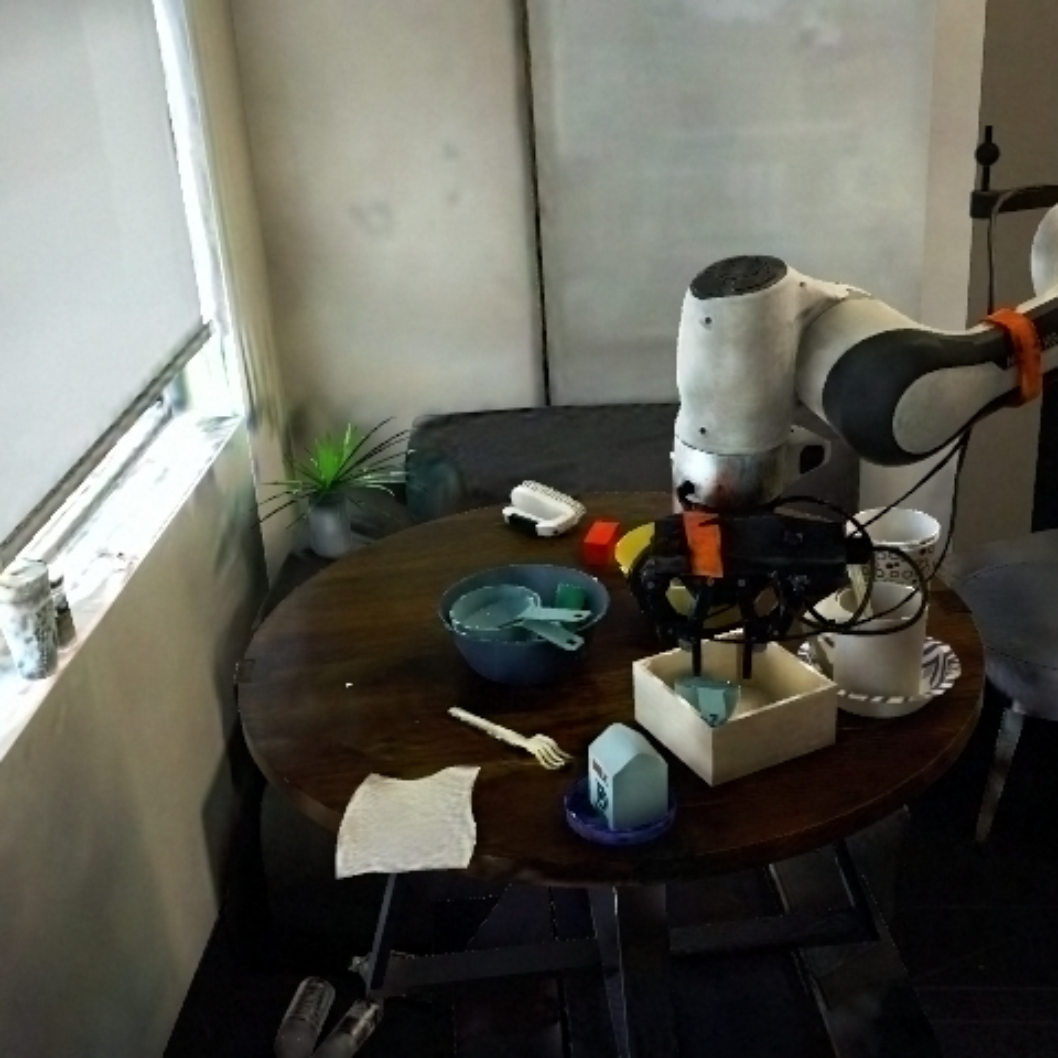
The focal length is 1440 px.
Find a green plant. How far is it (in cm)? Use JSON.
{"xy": [331, 497], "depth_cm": 274.7}
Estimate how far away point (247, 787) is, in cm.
282.9
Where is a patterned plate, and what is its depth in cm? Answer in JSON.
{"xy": [937, 662], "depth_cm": 136.3}
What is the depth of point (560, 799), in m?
1.25
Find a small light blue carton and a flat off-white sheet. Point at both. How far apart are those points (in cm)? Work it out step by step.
Small light blue carton: at (631, 783), depth ≈ 117.7 cm
Flat off-white sheet: at (426, 821), depth ≈ 122.8 cm
Gap across the image ≈ 17.5 cm
Depth gap = 122.8 - 117.7 = 5.1 cm
Total distance = sqrt(gap across the image^2 + depth gap^2) = sqrt(17.5^2 + 5.1^2) = 18.2 cm
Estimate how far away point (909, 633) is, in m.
1.29
